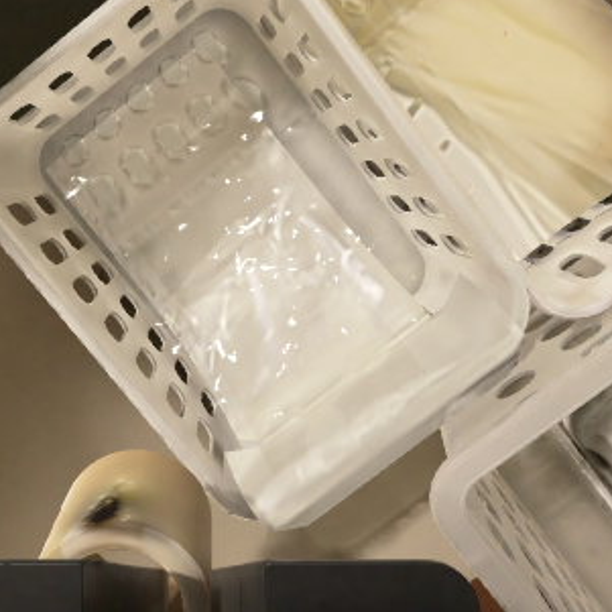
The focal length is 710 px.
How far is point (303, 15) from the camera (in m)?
0.219
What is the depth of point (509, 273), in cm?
22.1
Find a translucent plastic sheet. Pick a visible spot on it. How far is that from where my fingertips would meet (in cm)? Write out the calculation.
Where the fingertips would meet: at (194, 588), depth: about 16.3 cm
Translucent plastic sheet: at (373, 344), depth: about 24.3 cm
Ahead = object depth - fingertip depth = 24.3 - 16.3 = 8.0 cm
Right of the fingertips: about 5.9 cm
Down from the fingertips: about -4.6 cm
Straight-line distance = sqrt(ahead^2 + right^2 + down^2) = sqrt(8.0^2 + 5.9^2 + (-4.6)^2) = 11.0 cm
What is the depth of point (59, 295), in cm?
22.2
